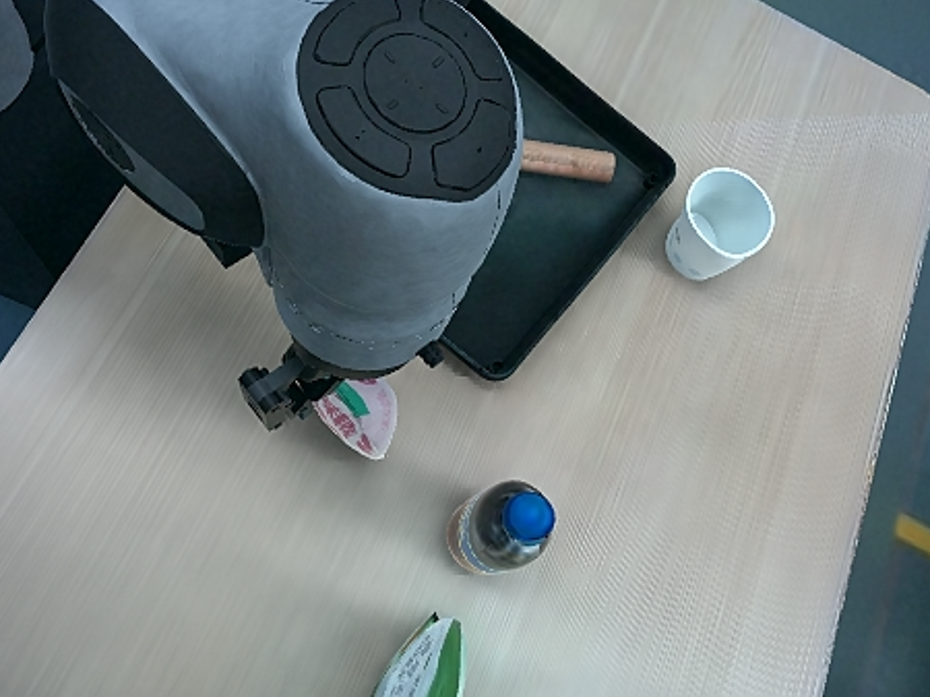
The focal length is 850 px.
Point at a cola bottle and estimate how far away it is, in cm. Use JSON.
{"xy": [480, 555], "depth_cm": 58.0}
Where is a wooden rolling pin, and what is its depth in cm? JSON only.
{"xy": [550, 158], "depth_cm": 76.4}
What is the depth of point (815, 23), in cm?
193.3
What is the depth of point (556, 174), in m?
0.777
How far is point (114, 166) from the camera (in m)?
0.324
